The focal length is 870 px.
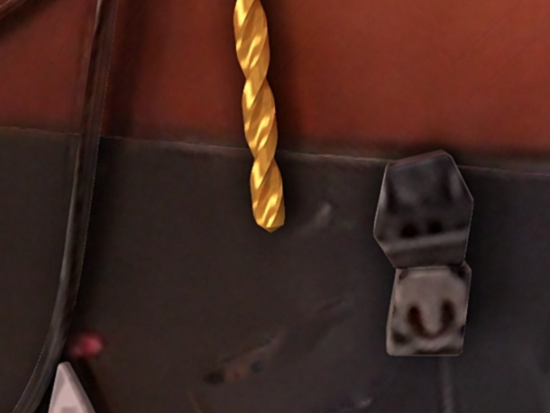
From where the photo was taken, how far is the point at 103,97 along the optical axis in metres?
0.19

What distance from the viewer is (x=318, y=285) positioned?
0.20 meters

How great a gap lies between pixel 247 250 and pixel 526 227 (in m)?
0.06

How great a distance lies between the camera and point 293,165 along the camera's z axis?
19.4cm

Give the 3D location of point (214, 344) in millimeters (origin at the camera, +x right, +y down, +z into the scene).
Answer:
(-14, 32, 206)

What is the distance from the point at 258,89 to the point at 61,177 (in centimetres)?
5.0

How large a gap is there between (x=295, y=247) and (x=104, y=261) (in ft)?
0.14

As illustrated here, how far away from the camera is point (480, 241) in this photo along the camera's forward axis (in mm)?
194

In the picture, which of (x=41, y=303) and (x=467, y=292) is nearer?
(x=467, y=292)

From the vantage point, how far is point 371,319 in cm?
20.1

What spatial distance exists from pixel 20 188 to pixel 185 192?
3.7cm

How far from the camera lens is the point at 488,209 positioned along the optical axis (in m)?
0.19

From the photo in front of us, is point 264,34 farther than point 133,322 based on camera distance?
No

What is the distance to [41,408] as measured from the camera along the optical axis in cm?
21.4

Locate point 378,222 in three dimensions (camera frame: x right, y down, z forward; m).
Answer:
(0.022, 0.003, 0.182)

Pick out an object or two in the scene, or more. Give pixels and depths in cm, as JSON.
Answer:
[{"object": "cord", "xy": [105, 13], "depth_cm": 18.5}, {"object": "small dark grey block", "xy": [436, 219], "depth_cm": 18.1}]

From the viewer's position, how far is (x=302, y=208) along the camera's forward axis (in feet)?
0.64
